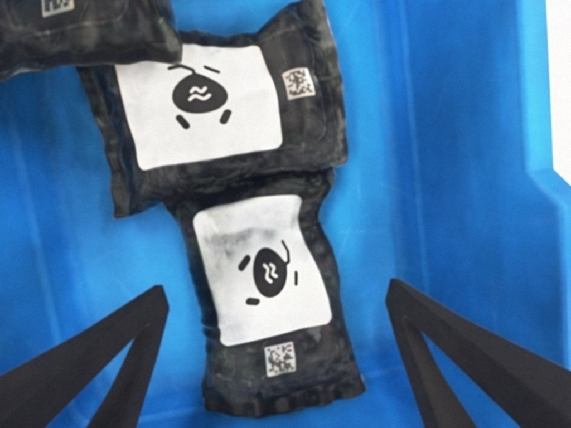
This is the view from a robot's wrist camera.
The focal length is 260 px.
### Estimate the true distance between the black packet seen at 277,334 and the spot at 215,305.
Approximately 3.2 cm

### distance from the spot at 551,76 to the spot at 248,335?
Approximately 23.7 cm

### How far does the spot at 266,330 sit from the spot at 126,381?
Approximately 5.7 cm

### What's the depth to the black packet seen at 277,334?
Approximately 12.3 cm

### Depth to the spot at 215,305, please.
Approximately 11.7 cm

### Estimate how far from the lens the spot at 266,330 is.
Approximately 12.2 cm

### depth from camera for the spot at 126,381
Approximately 8.6 cm

